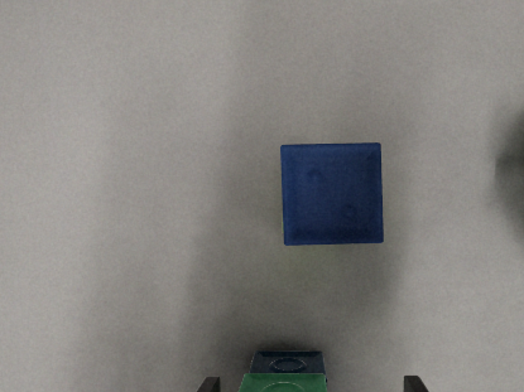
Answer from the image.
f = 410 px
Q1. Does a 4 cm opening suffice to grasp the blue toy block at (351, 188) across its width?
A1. No.

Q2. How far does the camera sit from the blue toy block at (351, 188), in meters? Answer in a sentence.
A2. Measured from the camera, the blue toy block at (351, 188) is 0.218 m away.

